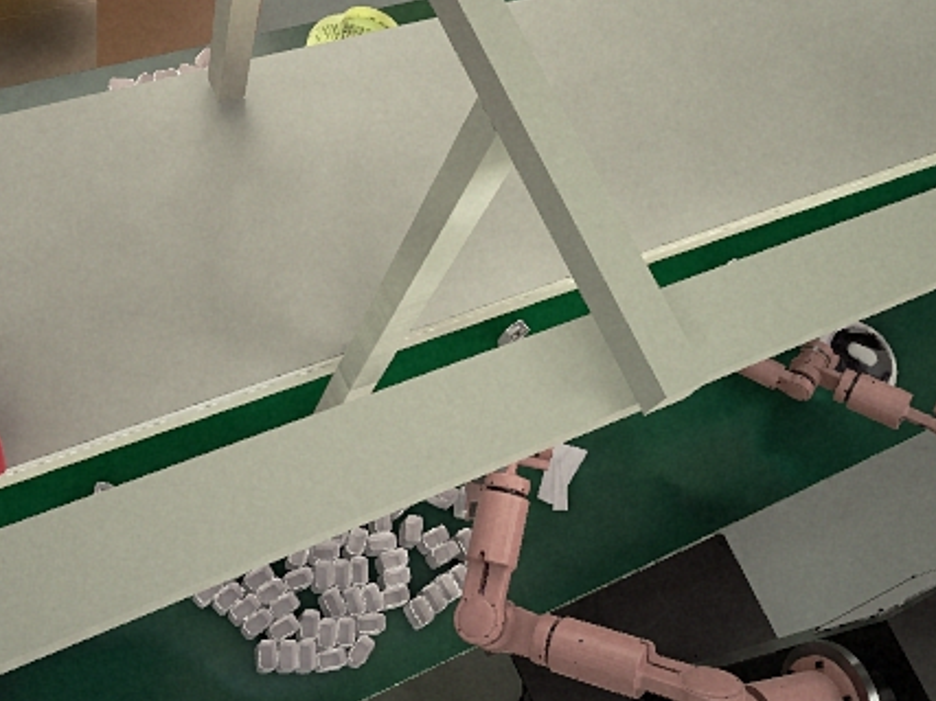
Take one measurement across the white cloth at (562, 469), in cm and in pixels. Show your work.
True size ≈ 11.0 cm
Edges: (551, 503), (570, 446)
Size in pixels = √((570 - 551)² + (503 - 446)²) = 60 px
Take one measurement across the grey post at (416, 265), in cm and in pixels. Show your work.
True size ≈ 5.7 cm
Edges: (394, 254), (442, 278)
Size in pixels = √((442 - 394)² + (278 - 254)²) = 54 px
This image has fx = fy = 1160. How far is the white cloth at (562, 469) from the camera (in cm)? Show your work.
Distance = focal length · true size / size in pixels = 1160 · 11.0 / 60 = 212.7 cm
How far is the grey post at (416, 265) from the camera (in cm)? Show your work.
Distance = focal length · true size / size in pixels = 1160 · 5.7 / 54 = 122.4 cm
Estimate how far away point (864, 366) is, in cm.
226.1
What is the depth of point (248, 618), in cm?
174.6
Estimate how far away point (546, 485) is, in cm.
200.5
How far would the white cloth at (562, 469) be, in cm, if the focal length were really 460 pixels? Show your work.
Distance = focal length · true size / size in pixels = 460 · 11.0 / 60 = 84.3 cm
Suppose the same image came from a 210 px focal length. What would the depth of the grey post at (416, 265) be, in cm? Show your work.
Distance = focal length · true size / size in pixels = 210 · 5.7 / 54 = 22.2 cm
